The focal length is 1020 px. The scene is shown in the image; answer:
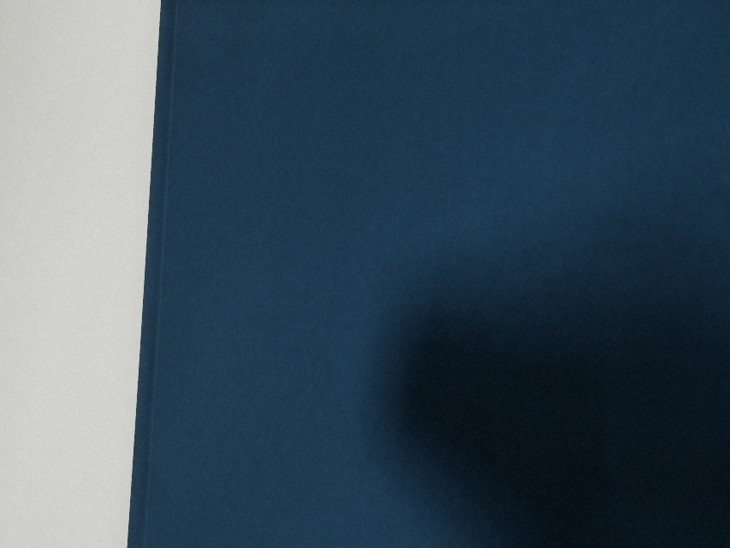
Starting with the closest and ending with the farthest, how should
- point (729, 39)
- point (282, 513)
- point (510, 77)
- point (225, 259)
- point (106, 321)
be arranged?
point (729, 39), point (510, 77), point (282, 513), point (225, 259), point (106, 321)

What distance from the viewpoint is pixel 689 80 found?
0.132m

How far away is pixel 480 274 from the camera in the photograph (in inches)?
6.08

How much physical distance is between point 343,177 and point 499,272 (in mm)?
41

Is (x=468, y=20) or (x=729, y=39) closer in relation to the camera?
(x=729, y=39)

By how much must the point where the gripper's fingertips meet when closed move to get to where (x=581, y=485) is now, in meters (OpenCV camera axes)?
(0.024, -0.003, 0.018)

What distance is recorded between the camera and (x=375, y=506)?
0.165 meters

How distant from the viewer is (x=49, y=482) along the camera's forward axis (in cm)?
28.2

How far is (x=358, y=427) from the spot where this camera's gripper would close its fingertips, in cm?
5.2

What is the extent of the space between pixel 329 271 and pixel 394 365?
2.4 centimetres

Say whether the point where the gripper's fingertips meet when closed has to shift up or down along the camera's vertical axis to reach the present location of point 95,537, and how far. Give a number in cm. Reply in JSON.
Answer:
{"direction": "down", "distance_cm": 3.5}

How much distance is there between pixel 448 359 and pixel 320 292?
0.109 feet

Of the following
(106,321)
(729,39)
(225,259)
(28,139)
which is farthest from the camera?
(28,139)

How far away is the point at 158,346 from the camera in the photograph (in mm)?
219

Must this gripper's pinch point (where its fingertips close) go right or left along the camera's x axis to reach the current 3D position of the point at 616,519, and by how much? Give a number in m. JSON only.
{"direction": "right", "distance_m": 0.028}

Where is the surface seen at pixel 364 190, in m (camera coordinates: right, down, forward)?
(0.000, -0.014, 0.176)

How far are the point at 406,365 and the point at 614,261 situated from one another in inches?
1.61

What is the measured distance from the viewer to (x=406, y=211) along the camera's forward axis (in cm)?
16.8

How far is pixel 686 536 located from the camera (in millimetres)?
125

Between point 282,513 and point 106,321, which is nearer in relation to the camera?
point 282,513

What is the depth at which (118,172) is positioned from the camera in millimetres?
274

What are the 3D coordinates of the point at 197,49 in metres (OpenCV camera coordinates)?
(-0.036, -0.049, 0.221)

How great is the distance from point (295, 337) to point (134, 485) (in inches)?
2.38

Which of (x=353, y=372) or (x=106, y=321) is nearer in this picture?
(x=353, y=372)

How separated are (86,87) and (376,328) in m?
0.160

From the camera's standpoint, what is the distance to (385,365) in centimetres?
16.7

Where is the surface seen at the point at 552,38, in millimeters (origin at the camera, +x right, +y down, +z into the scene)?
(28, -35, 149)
